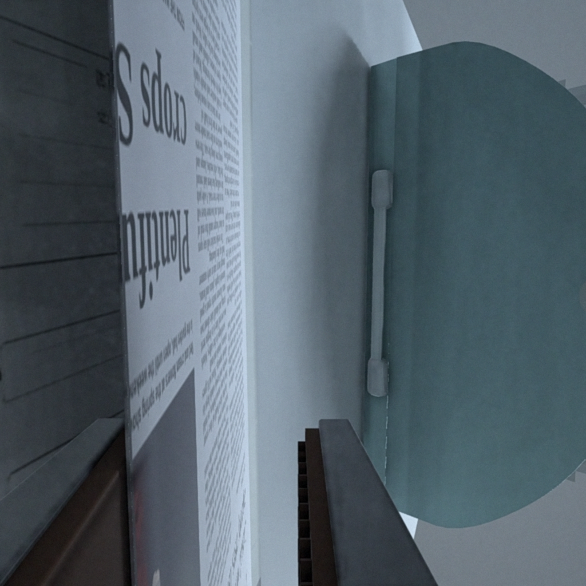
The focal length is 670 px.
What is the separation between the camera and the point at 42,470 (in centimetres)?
7.7

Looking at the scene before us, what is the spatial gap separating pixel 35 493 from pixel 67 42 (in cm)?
10.5

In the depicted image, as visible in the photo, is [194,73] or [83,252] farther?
[83,252]

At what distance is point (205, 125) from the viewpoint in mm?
144

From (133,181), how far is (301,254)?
0.847ft

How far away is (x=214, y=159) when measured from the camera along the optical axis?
0.159 m

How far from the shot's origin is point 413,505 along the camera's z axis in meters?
0.490

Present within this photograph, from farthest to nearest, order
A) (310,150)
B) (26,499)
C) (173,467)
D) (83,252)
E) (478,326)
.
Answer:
1. (478,326)
2. (310,150)
3. (83,252)
4. (173,467)
5. (26,499)

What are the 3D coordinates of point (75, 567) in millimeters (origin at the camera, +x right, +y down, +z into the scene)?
(-21, 26, 64)

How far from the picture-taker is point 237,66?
8.84 inches

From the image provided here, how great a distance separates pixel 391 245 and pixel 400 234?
0.011m

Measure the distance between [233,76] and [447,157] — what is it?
0.930 ft

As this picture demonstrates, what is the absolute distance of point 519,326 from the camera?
429 millimetres

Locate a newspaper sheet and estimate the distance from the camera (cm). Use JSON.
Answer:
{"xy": [198, 480], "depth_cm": 13.0}

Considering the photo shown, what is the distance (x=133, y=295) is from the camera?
82mm

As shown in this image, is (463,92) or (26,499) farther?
(463,92)

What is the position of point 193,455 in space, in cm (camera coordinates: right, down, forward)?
(-1.9, 3.0, 12.5)

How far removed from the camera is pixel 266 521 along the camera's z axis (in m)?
0.294
